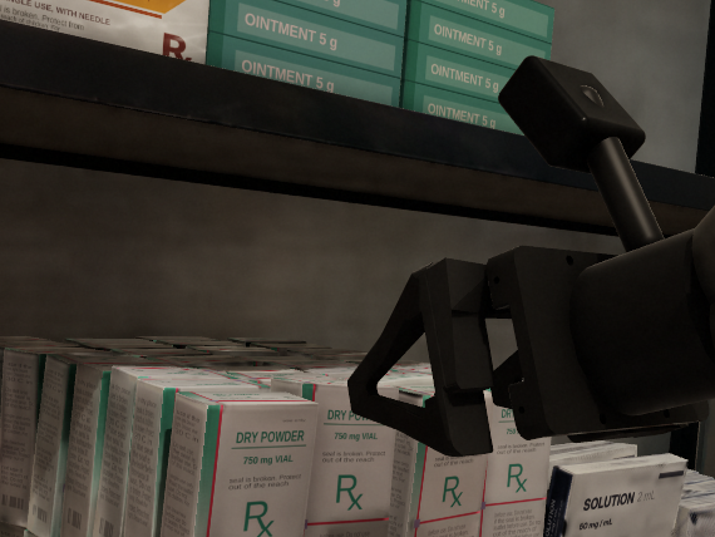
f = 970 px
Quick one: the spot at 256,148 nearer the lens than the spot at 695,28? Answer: Yep
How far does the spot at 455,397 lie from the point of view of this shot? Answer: 0.332 m
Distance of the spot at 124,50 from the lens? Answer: 0.434 m
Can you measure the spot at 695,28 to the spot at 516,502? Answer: 0.940 m
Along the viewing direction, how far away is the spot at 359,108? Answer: 0.525 m
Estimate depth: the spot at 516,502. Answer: 0.638 m
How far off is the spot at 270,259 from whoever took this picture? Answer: 0.906 m
